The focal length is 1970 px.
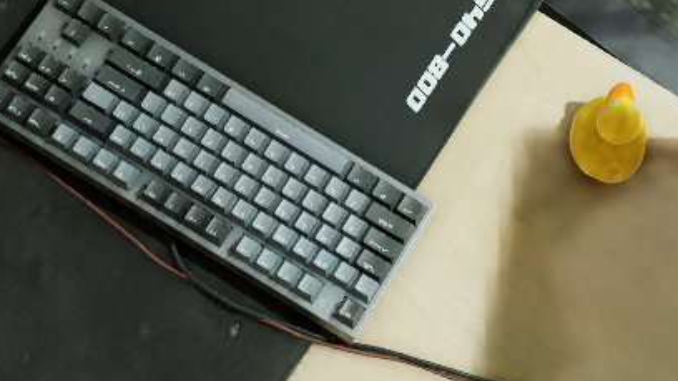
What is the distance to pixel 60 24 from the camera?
5.271ft

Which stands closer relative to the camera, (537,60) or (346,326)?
(346,326)

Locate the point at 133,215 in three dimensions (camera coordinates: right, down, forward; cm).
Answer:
(-16.5, 2.0, 159.1)

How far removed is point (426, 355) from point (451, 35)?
27.1 cm

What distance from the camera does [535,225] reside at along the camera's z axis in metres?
1.61

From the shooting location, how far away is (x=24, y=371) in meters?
1.55

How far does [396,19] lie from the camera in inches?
64.91

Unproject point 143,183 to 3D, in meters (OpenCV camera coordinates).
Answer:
(-0.155, -0.005, 1.571)

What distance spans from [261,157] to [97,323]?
18.6 cm

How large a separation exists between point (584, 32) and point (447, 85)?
0.79 meters

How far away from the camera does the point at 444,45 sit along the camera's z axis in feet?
5.40

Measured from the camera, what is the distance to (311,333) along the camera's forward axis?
5.152 feet

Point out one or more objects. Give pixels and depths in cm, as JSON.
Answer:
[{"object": "keyboard", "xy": [112, 84], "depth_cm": 158.6}, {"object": "yellow rubber duck", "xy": [609, 140], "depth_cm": 159.0}]

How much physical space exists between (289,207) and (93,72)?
195mm

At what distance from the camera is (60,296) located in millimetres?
1569

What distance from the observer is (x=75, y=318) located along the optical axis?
5.137ft
